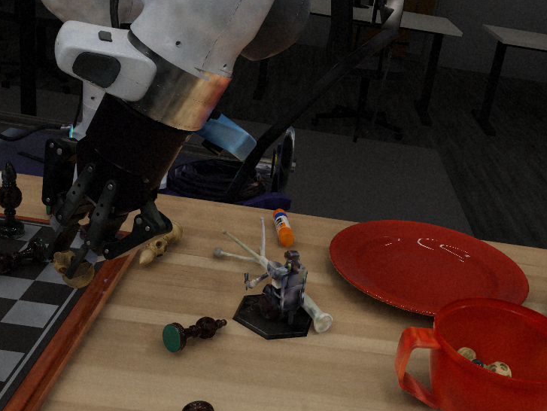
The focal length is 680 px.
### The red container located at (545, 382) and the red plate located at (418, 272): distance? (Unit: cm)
32.6 cm.

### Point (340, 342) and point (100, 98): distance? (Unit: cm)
63.1 cm.

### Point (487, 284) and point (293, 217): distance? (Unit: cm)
29.6 cm.

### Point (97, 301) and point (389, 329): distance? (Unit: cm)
31.5 cm.

